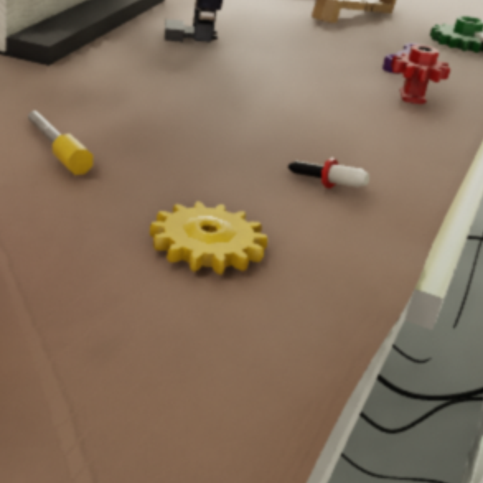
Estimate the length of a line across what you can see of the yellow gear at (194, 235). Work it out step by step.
Actual span: about 7.7 cm
Edge pixels: (150, 230), (266, 245)
Apparent span = sqrt((266 - 150)^2 + (245 - 230)^2) = 117 px
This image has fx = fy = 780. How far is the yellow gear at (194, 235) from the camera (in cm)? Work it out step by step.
Distance from the camera = focal length * actual span / apparent span = 780 * 7.7 / 117 = 51.3 cm
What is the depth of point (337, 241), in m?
0.54
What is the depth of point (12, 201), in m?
0.55
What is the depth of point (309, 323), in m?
0.45
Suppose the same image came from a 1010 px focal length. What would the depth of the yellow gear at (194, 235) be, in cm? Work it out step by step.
Distance from the camera = focal length * actual span / apparent span = 1010 * 7.7 / 117 = 66.5 cm
